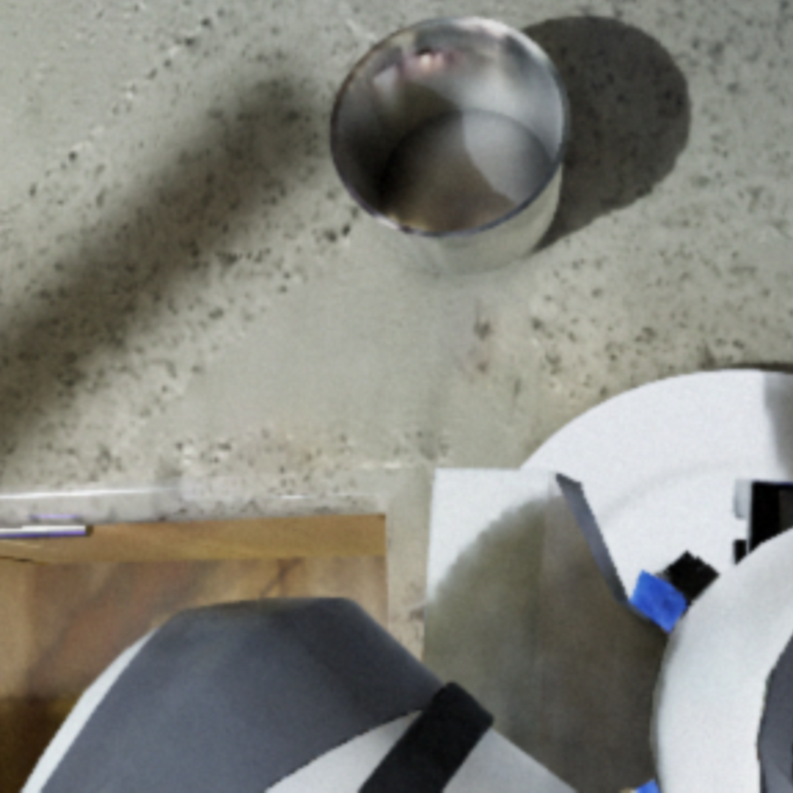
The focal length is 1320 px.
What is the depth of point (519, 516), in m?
0.35
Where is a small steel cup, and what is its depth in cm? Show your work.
Location: (428, 100)
Opposite edges: (370, 49), (547, 226)
Apparent size = √((547 − 370)² + (226 − 49)²) = 250 px
Actual size ≈ 10.4 cm
Distance from the camera = focal length × actual size / apparent size = 1320 × 10.4 / 250 = 54.9 cm
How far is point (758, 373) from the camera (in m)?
0.52
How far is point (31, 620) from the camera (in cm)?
150.5
